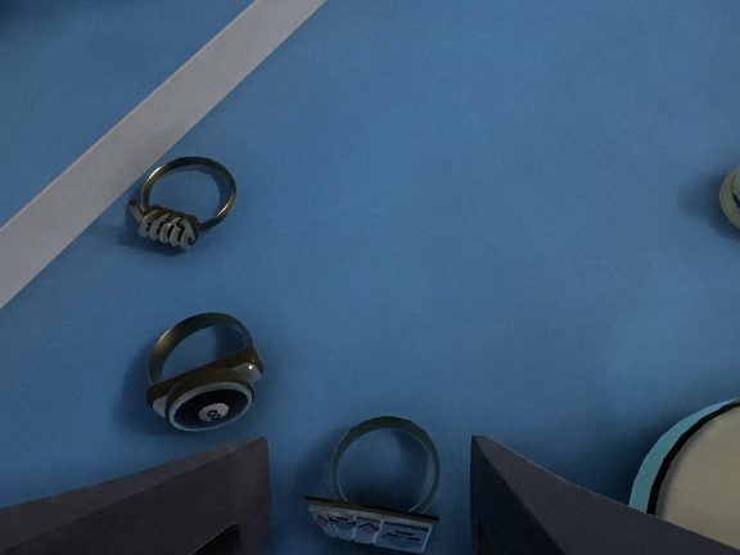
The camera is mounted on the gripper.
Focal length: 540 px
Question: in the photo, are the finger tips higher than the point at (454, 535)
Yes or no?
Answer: yes

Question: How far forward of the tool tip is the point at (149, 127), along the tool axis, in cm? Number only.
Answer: 3.9

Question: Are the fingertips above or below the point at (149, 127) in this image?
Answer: below

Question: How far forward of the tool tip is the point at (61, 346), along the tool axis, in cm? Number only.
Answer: 2.2

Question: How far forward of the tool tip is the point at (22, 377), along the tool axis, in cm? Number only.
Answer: 1.9

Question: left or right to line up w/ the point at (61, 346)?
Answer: left

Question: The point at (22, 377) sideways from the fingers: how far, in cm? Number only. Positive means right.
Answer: -7.1

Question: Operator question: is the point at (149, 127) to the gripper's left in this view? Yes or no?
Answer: yes

